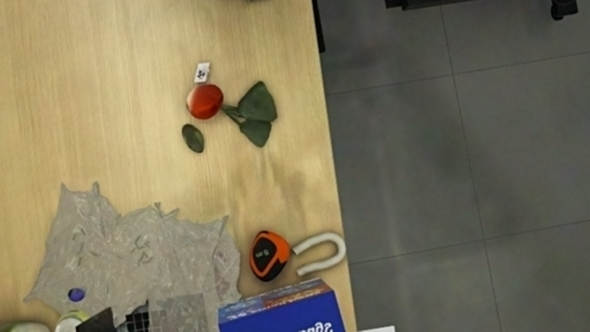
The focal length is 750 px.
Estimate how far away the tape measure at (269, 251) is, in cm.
154.7
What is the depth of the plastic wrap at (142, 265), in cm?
156.9
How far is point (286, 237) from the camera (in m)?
1.61
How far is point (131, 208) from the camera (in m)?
1.59
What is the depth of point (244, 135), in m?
1.62
